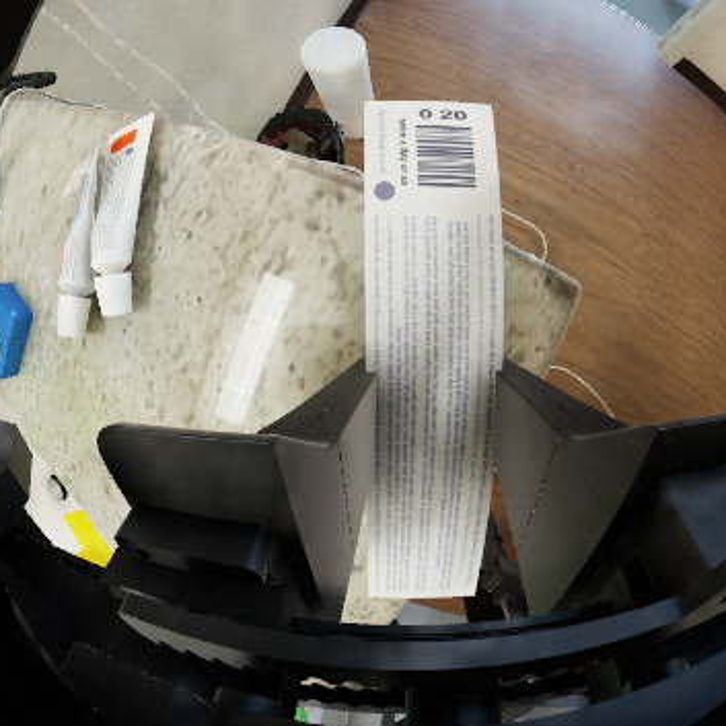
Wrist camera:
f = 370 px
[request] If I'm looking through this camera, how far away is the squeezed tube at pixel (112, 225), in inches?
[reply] Close to 5.3 inches.
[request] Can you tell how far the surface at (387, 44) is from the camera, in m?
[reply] Close to 0.853 metres.
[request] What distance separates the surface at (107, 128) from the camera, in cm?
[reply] 14.5 centimetres from the camera.
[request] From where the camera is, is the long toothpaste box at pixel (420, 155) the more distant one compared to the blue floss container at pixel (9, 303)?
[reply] no
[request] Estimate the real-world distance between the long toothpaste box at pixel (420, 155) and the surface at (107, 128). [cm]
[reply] About 18.6 centimetres apart.
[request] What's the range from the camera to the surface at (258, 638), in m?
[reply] 0.029 metres.
